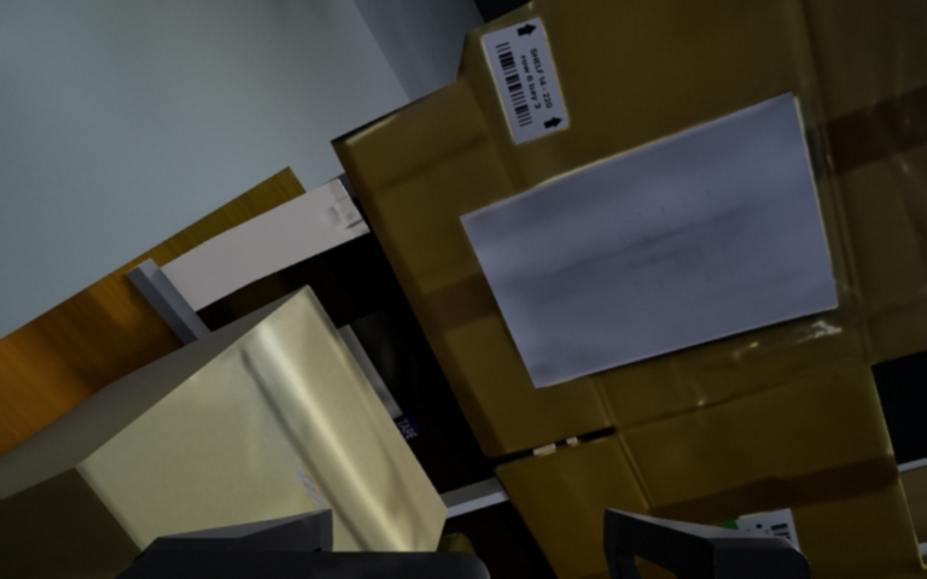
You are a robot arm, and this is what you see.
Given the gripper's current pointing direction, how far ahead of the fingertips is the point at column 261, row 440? 0.181 m.
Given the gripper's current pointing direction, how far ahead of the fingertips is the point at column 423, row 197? 0.362 m.
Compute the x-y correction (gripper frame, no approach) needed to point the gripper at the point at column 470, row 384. 0.006 m right, 0.062 m down.
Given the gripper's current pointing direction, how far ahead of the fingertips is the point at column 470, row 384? 0.434 m.
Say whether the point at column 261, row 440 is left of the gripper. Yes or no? Yes.
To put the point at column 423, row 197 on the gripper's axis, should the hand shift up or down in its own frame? Up.
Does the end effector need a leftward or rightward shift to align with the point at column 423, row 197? Left.
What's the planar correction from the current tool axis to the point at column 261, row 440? 0.133 m left, 0.035 m down.
